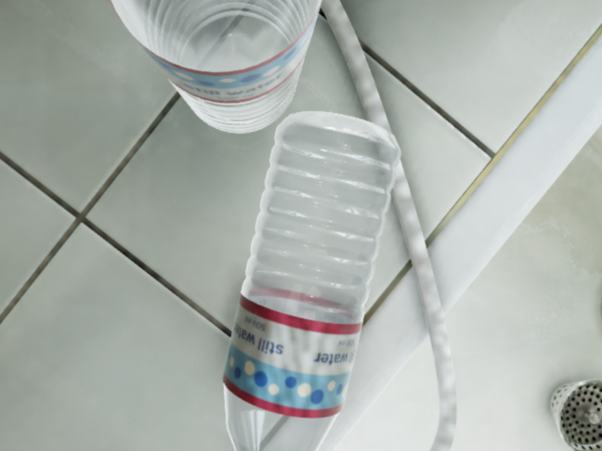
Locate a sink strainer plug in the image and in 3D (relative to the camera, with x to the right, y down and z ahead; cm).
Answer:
(598,404), at (31.8, 19.2, 53.7)

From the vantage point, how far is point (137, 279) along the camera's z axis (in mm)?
268

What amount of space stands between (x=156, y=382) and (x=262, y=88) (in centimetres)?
18.6

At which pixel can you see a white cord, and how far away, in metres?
[430,300], 0.270 metres

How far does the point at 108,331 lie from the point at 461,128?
229 mm

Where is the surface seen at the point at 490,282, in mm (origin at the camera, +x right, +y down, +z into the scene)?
(206, 63, 543)

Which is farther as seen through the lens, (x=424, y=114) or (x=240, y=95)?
(x=424, y=114)

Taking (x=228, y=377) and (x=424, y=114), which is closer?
(x=228, y=377)

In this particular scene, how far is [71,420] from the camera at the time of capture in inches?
10.61

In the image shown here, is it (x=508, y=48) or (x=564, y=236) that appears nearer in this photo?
(x=508, y=48)

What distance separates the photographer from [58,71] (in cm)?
25.9

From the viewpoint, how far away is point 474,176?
0.918 ft

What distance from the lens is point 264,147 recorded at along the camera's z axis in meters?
0.27

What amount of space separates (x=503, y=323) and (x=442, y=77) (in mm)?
365

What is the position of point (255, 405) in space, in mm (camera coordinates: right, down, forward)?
(-20, 80, 217)

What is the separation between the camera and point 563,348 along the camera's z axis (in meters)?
0.56

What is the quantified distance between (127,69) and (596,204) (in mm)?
513

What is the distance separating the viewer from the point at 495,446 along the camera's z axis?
55.4 centimetres

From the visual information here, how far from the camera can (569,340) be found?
56.2 centimetres
